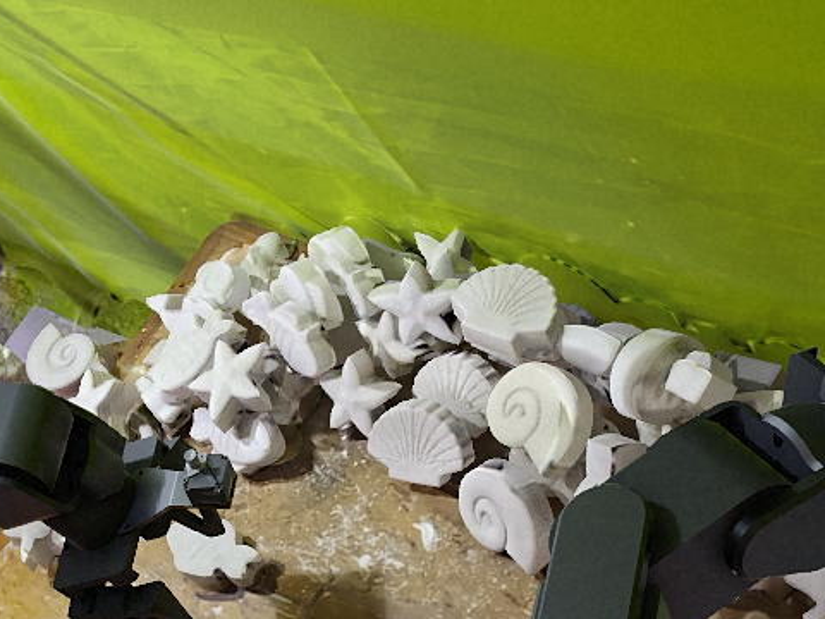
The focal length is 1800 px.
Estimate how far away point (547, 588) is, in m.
0.802
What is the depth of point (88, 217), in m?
1.775
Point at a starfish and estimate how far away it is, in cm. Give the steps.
Pixel: (231, 396)
Endpoints: (205, 402), (276, 354)
Size in pixels = √((276 − 205)² + (402 − 354)²) = 86 px
Actual size ≈ 6.3 cm
Distance from the camera = focal length × actual size ÷ size in pixels = 1800 × 6.3 ÷ 86 = 131.9 cm
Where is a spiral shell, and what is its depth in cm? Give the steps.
Pixel: (535, 411)
Endpoints: (515, 448), (573, 376)
Size in pixels = √((573 − 515)² + (448 − 376)²) = 92 px
Actual size ≈ 6.2 cm
Distance from the camera = focal length × actual size ÷ size in pixels = 1800 × 6.2 ÷ 92 = 121.3 cm
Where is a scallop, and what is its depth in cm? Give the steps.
Pixel: (507, 315)
Endpoints: (460, 325), (556, 296)
Size in pixels = √((556 − 460)² + (325 − 296)²) = 100 px
Actual size ≈ 6.6 cm
Distance from the camera = focal length × actual size ÷ size in pixels = 1800 × 6.6 ÷ 100 = 118.8 cm
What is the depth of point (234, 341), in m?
1.350
